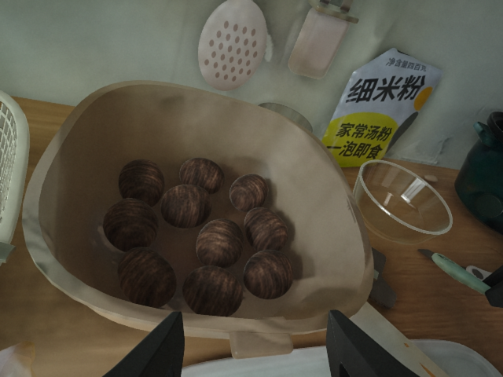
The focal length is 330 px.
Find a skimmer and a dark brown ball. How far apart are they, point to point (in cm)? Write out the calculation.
Skimmer: pixel (230, 42), depth ≈ 34.6 cm
Dark brown ball: pixel (222, 239), depth ≈ 27.6 cm
Difference in the image plane ≈ 19.9 cm
Depth difference = 34.6 − 27.6 = 7.0 cm
Distance = √(difference in the image plane² + depth difference²) = √(19.9² + 7.0²) = 21.1 cm
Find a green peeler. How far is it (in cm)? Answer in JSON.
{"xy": [460, 272], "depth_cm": 29.5}
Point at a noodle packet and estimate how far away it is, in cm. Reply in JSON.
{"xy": [387, 109], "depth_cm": 46.5}
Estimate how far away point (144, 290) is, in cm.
22.7
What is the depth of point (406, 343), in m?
0.28
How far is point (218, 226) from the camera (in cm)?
28.4
